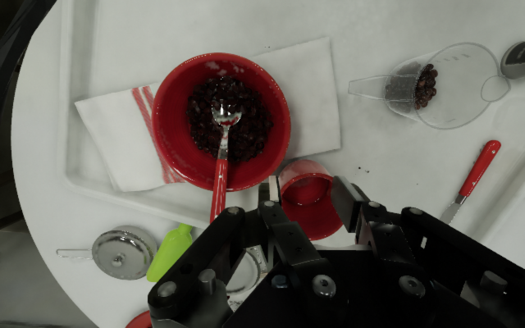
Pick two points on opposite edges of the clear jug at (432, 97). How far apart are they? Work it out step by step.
True size ≈ 8.4 cm
Edges: (418, 56), (443, 130)
Apparent size = √((443 - 418)² + (130 - 56)²) = 78 px
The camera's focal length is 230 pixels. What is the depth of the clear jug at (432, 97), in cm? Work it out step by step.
Depth = focal length × true size / apparent size = 230 × 8.4 / 78 = 24.8 cm
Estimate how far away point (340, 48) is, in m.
0.296
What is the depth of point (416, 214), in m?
0.114
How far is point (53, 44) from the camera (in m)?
0.310
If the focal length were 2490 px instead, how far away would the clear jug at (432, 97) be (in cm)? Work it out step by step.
Depth = focal length × true size / apparent size = 2490 × 8.4 / 78 = 268.2 cm
